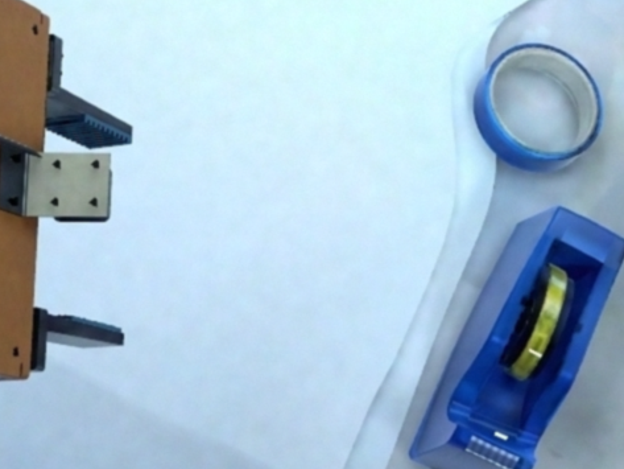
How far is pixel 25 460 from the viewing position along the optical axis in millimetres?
1009

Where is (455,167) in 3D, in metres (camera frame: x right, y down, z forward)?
(0.106, -0.050, 1.094)

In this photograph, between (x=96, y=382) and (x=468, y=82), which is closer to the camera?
(x=96, y=382)

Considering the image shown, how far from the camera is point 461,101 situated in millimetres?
1108

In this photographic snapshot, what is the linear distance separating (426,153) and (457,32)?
0.324ft

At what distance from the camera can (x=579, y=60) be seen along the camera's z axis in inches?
44.67

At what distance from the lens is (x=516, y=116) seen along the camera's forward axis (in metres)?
1.118

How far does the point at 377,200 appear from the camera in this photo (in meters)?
1.081

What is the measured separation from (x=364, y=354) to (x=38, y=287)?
234mm

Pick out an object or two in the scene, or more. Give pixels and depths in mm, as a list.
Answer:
- blue tape roll (484, 108): 1085 mm
- yellow tape roll (532, 340): 978 mm

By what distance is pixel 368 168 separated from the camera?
3.560 ft

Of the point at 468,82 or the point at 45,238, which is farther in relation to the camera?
the point at 468,82

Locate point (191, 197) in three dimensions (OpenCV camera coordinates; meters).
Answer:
(-0.086, -0.027, 1.063)

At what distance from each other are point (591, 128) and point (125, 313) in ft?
1.199

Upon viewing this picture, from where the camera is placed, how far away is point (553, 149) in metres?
1.116

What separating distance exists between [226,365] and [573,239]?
0.840ft

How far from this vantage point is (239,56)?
109.1 centimetres
